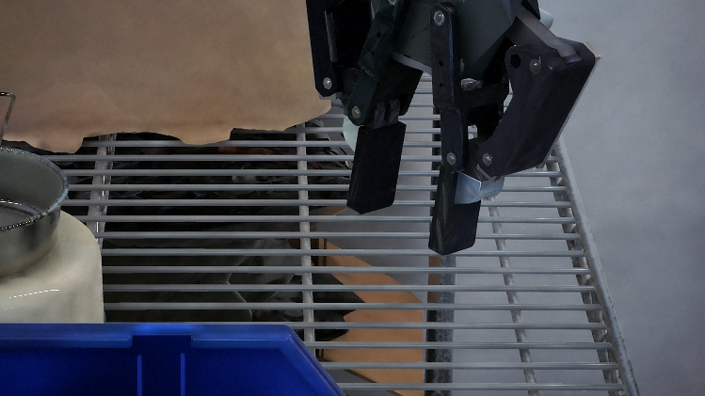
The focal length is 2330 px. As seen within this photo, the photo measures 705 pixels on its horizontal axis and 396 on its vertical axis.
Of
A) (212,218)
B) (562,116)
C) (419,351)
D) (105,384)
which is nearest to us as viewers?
(105,384)

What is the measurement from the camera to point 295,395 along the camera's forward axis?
2.828 ft

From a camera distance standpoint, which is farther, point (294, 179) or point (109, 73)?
point (294, 179)

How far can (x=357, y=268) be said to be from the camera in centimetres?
120.1

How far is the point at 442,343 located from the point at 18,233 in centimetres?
21.9

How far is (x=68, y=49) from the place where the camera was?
4.434 ft

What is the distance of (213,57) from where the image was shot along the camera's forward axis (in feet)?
4.44

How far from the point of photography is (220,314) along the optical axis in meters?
1.73

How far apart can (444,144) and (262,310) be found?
1.00 metres

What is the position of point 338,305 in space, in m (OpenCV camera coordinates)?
(-0.007, 0.054, 1.164)

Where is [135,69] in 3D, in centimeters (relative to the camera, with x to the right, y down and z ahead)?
(-12.6, -7.5, 135.3)

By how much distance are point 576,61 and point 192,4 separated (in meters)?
0.49

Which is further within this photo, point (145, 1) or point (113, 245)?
point (113, 245)

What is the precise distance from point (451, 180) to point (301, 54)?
0.43 metres

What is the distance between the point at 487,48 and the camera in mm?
912

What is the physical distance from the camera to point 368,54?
0.95 metres

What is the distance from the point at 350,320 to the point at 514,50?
1095 mm

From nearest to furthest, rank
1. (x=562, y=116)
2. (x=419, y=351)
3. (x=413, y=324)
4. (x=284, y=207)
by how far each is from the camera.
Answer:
1. (x=562, y=116)
2. (x=413, y=324)
3. (x=284, y=207)
4. (x=419, y=351)

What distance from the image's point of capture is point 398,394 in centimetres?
190.5

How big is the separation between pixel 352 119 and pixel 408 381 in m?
0.98

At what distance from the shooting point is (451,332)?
2.06 meters

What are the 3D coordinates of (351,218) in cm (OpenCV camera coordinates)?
(-0.1, 1.1, 125.5)

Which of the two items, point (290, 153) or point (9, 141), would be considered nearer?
point (9, 141)
